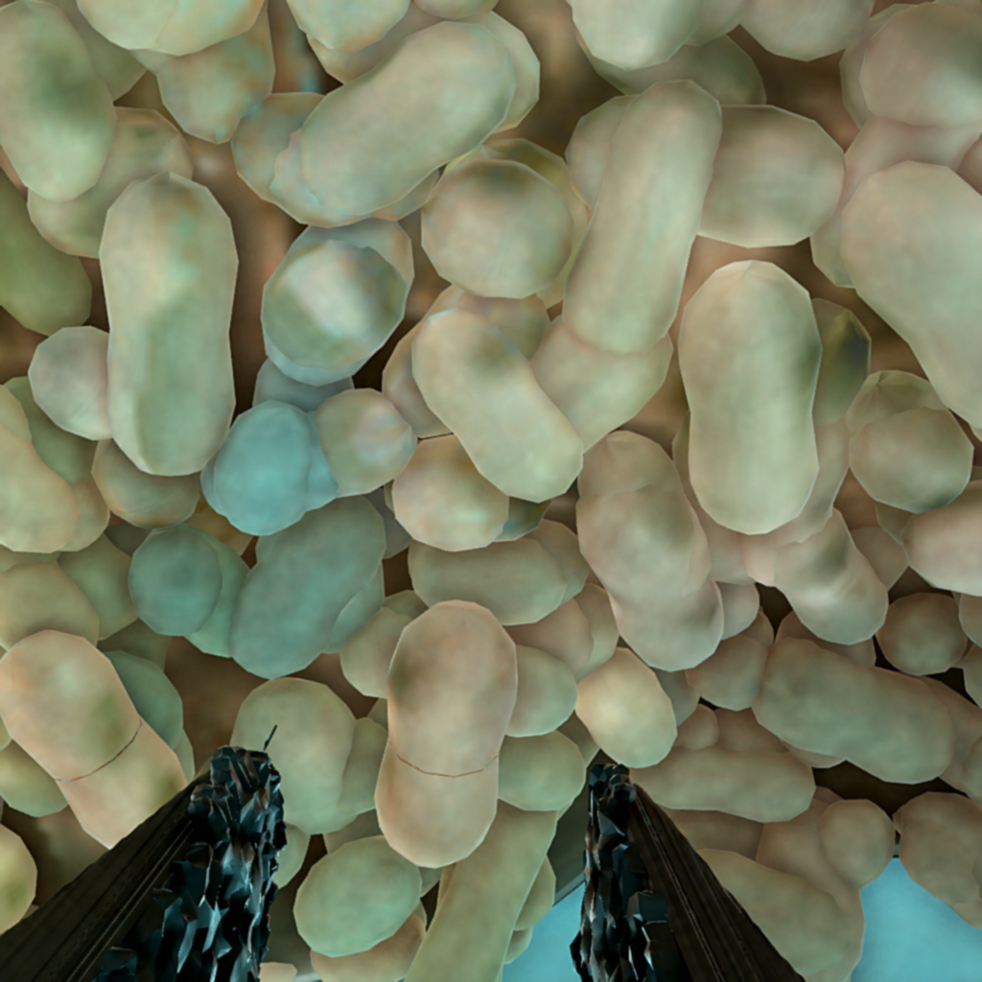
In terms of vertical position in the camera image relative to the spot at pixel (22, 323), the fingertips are further down.
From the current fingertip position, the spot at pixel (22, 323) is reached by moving 5 cm left, 4 cm up and 4 cm forward.
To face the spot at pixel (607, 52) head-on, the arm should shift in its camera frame up.
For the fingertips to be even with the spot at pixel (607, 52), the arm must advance 3 cm.
